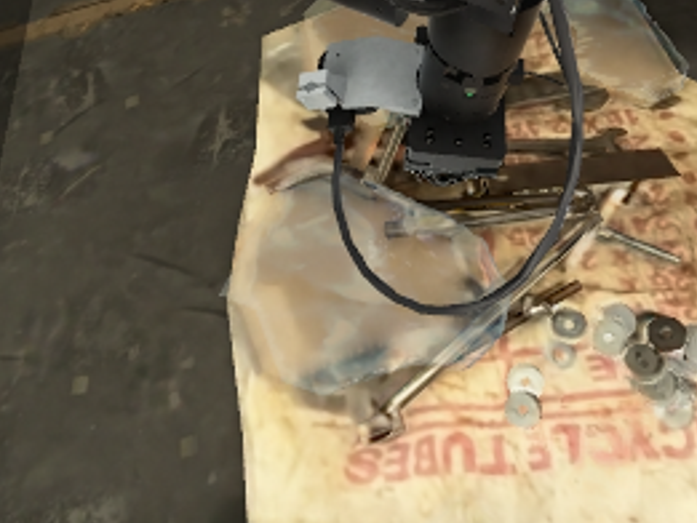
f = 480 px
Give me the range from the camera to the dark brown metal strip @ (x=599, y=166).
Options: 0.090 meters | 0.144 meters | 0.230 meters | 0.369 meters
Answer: 0.369 meters
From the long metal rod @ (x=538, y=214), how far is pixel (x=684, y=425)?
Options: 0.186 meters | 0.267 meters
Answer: 0.186 meters
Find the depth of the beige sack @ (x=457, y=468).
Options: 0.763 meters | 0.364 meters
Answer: 0.364 meters
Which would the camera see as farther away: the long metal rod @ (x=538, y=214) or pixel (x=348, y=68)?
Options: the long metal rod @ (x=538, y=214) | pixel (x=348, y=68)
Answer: the long metal rod @ (x=538, y=214)
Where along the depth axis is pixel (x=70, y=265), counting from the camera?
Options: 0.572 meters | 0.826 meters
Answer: 0.572 meters
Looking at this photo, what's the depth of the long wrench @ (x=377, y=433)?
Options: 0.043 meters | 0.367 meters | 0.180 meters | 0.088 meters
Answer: 0.367 meters
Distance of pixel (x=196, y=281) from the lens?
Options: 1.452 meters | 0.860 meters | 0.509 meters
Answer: 0.509 meters
